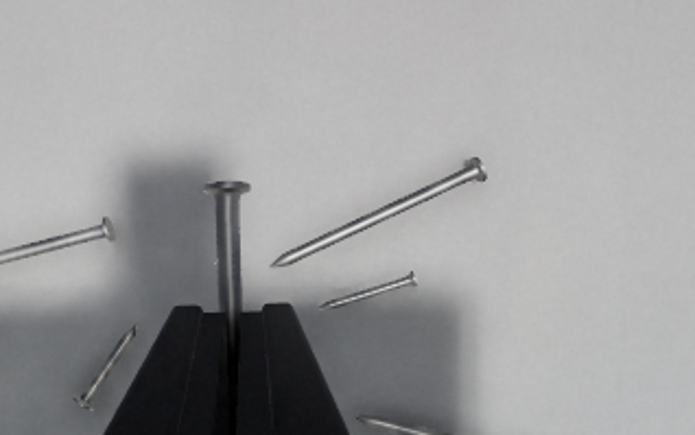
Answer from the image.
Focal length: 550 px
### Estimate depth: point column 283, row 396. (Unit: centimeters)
Approximately 4.8 cm

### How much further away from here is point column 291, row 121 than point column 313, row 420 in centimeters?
Approximately 10.3 cm

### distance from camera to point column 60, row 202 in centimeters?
Approximately 13.4 cm

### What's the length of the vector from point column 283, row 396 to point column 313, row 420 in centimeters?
Approximately 0.5 cm

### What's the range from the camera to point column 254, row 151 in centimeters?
Approximately 14.4 cm

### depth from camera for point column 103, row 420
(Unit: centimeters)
Approximately 12.9 cm

